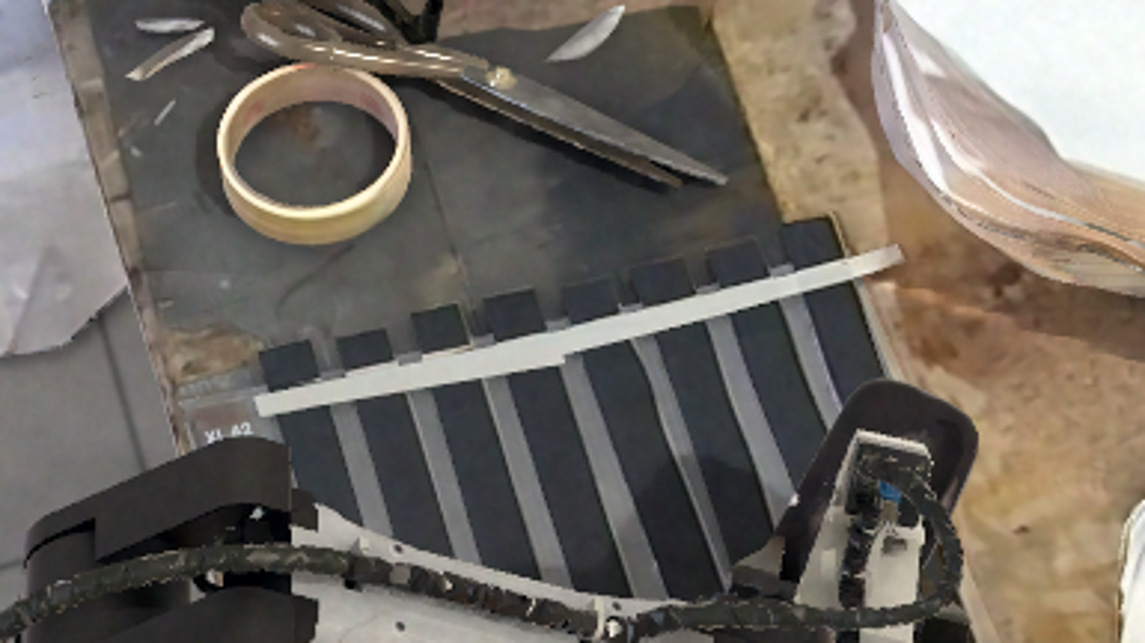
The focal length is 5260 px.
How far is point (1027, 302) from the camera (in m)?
2.454
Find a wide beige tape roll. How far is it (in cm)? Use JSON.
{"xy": [248, 105], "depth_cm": 251.0}
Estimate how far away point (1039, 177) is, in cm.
231.2
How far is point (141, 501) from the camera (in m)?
1.903
